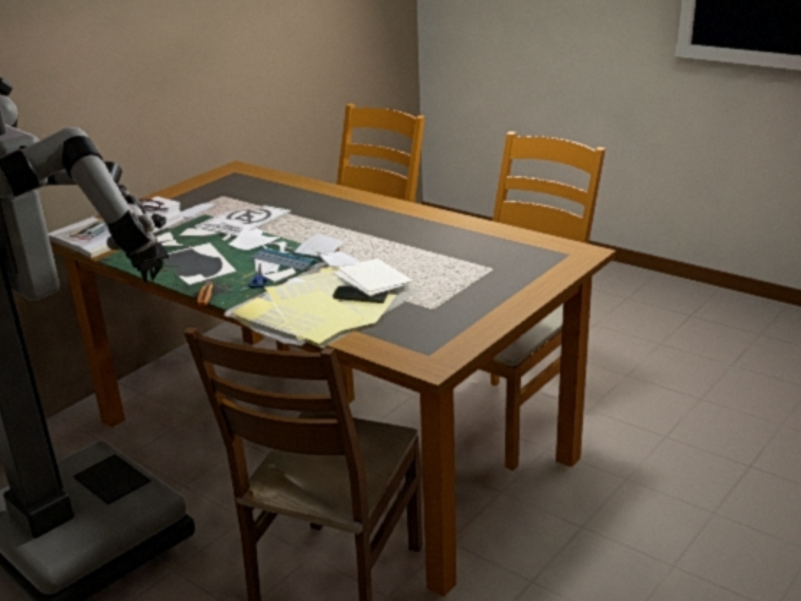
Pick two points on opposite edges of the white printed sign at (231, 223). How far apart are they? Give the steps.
Physical size ≈ 25.4 cm
Endpoints: (197, 228), (275, 218)
Apparent size = √((275 − 197)² + (228 − 218)²) = 79 px
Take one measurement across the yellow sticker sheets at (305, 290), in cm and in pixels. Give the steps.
Physical size ≈ 21.3 cm
Endpoints: (269, 296), (344, 284)
Apparent size = √((344 − 269)² + (296 − 284)²) = 76 px
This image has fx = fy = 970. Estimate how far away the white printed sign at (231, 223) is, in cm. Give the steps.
Distance = focal length × physical size ÷ apparent size = 970 × 25.4 ÷ 79 = 311.9 cm
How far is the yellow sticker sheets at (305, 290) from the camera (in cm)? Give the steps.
Distance = focal length × physical size ÷ apparent size = 970 × 21.3 ÷ 76 = 271.9 cm
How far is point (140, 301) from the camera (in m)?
3.77
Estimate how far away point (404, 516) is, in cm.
298.1
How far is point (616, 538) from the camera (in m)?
2.85
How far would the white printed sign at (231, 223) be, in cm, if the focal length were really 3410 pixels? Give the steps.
Distance = focal length × physical size ÷ apparent size = 3410 × 25.4 ÷ 79 = 1096.4 cm
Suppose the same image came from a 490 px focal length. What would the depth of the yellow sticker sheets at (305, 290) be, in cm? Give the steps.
Distance = focal length × physical size ÷ apparent size = 490 × 21.3 ÷ 76 = 137.3 cm
